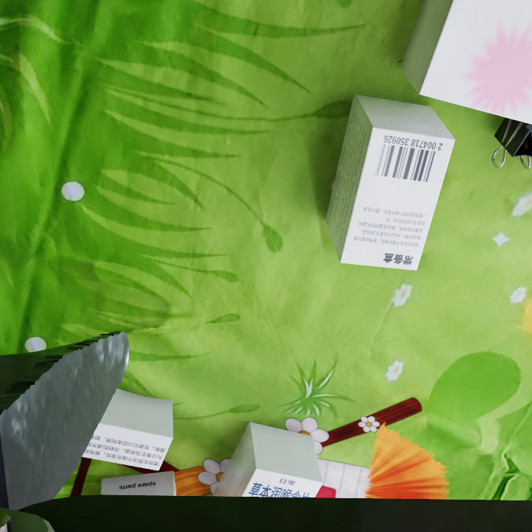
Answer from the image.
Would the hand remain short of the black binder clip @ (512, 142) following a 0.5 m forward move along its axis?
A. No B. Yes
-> A
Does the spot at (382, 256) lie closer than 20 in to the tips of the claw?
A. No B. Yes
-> B
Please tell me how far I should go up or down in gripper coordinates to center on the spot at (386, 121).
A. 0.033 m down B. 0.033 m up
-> B
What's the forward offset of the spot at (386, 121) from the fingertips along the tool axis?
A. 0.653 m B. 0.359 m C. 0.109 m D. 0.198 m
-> D
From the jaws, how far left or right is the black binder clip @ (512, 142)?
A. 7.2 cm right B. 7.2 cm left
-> A
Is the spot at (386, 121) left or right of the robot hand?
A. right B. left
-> A
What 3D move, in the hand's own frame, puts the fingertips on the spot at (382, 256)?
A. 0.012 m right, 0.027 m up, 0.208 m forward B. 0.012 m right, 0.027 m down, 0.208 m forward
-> B
